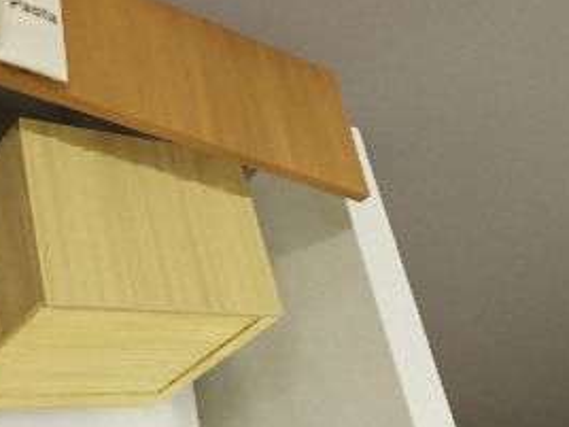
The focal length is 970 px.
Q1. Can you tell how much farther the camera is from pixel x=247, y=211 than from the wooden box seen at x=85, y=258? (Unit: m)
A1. 0.29 m

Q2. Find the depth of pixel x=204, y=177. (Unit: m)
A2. 1.55 m

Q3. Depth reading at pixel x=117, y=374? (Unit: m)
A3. 1.51 m

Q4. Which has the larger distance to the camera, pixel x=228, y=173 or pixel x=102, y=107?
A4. Pixel x=228, y=173

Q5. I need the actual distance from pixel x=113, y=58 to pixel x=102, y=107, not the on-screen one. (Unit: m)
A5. 0.11 m

